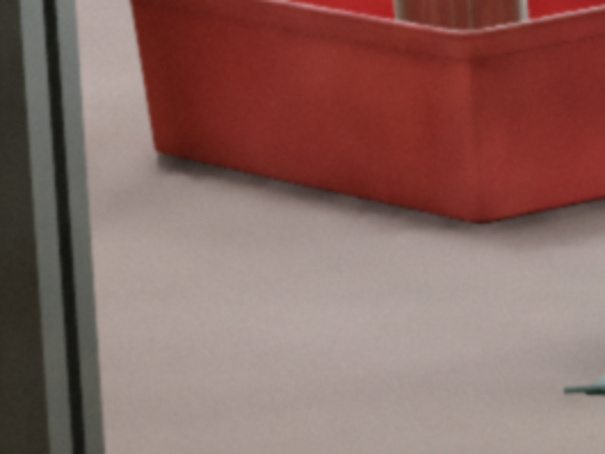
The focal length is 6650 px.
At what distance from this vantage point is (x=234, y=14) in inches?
138.01

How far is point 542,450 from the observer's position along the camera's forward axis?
2.909 m

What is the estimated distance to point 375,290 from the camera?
324.5 centimetres

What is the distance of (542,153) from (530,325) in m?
0.248

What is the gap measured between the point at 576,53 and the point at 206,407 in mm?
435

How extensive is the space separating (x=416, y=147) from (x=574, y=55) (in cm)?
9.4

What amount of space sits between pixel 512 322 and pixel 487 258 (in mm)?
146

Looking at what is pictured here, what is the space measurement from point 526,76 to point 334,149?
0.139m

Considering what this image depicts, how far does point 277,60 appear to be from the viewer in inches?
137.17

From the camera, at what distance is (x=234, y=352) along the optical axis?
3133 mm

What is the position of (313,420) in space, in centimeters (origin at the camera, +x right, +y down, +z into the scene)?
(0.5, 8.7, 298.9)

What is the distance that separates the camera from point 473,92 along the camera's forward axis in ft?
11.004

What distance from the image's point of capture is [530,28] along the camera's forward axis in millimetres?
3361

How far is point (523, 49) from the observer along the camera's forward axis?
11.028 ft

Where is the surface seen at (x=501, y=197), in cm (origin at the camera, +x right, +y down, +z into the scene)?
(10.1, -1.5, 337.5)

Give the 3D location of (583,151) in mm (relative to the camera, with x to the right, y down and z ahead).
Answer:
(144, -39, 3400)

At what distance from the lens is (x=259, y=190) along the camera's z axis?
3501 mm
